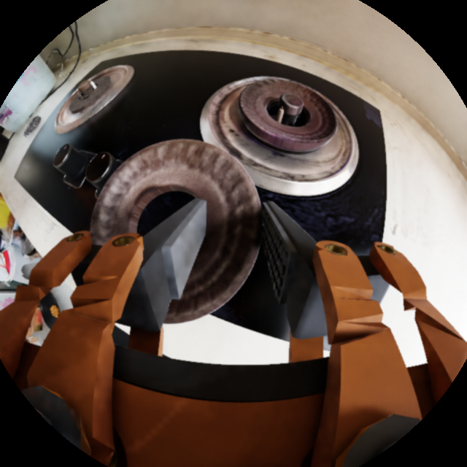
The black control knob seen at x=75, y=161: left or right of the hand?
left

vertical offset, wrist-cam image, gripper line to the black control knob seen at x=75, y=161
Give it in inches. Count down as positive.
-2

How far forward is the black control knob seen at x=75, y=161, measured from the fingertips along where the gripper points, in inches?
3

